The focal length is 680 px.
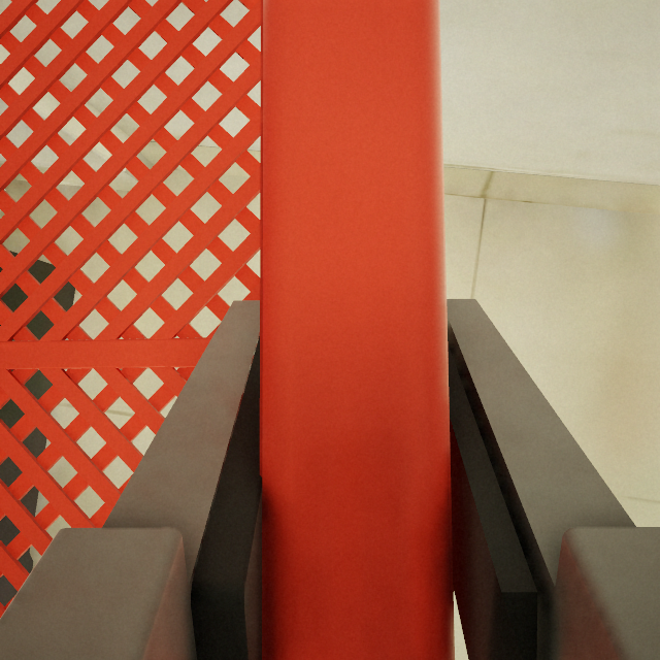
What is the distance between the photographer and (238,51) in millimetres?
145

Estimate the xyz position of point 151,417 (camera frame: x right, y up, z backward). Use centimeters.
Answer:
(-3.6, -1.8, -14.0)

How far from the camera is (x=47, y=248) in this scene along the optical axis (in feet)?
0.482

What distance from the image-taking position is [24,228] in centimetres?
14.8

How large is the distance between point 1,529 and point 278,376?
847mm

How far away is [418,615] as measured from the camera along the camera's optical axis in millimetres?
45

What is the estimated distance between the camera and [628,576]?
0.033 metres

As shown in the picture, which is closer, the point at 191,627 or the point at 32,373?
the point at 191,627

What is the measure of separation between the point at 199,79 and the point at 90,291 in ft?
0.165

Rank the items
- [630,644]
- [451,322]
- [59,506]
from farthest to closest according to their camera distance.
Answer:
[59,506], [451,322], [630,644]

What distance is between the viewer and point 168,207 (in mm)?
143

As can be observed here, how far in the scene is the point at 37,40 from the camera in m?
0.151

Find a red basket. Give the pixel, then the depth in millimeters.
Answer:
[358, 83], 48 millimeters

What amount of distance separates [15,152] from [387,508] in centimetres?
13.6

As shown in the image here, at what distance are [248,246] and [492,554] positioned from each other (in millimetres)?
107

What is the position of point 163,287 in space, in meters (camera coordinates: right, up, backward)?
(-0.034, 0.009, -0.142)

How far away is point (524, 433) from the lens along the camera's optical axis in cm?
5.2

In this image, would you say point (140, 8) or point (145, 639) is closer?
point (145, 639)
